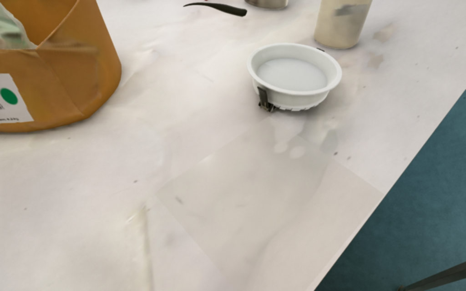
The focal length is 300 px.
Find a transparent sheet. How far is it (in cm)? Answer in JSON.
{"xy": [309, 207], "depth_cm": 37.1}
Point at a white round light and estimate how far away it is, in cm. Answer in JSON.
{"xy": [279, 67], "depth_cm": 55.4}
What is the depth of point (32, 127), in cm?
46.2
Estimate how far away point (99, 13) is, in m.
0.548
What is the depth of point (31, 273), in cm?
32.0
